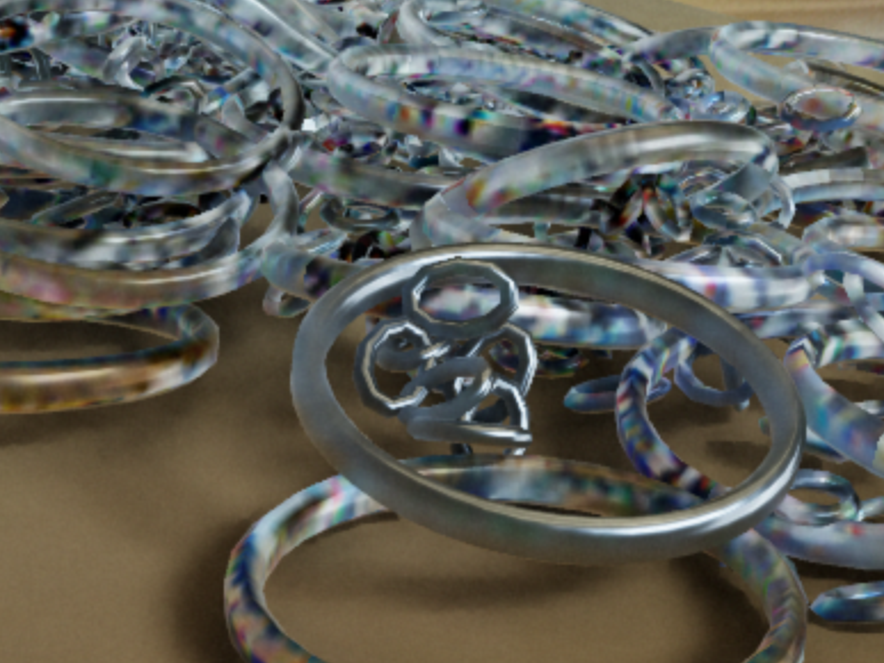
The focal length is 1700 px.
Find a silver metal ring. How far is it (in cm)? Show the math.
Position in the image: (768, 385)
Endpoints: (292, 361), (803, 446)
Apparent size = √((803 - 292)² + (446 - 361)²) = 518 px
Real size ≈ 2.4 cm
Distance from the camera = focal length · real size / apparent size = 1700 · 2.4 / 518 = 7.9 cm
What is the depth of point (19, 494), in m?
0.082
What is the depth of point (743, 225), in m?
0.106
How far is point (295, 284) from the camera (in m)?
0.094
